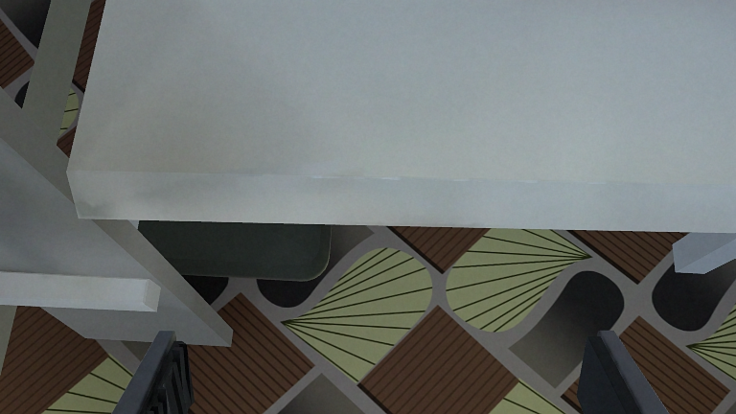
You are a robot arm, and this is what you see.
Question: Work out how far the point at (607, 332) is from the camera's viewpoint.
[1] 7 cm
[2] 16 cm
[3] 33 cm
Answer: 2

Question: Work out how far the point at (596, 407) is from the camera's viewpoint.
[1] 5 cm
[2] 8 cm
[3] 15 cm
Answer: 3

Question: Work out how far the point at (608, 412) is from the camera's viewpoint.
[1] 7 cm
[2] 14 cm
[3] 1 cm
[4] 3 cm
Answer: 2

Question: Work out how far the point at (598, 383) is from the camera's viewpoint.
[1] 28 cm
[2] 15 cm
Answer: 2

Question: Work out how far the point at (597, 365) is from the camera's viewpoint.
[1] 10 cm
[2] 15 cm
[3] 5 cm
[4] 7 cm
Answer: 2

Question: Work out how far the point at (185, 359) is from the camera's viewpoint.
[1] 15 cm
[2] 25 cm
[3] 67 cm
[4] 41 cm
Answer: 1

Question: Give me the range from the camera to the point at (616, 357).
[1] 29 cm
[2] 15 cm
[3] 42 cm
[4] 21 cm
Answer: 2

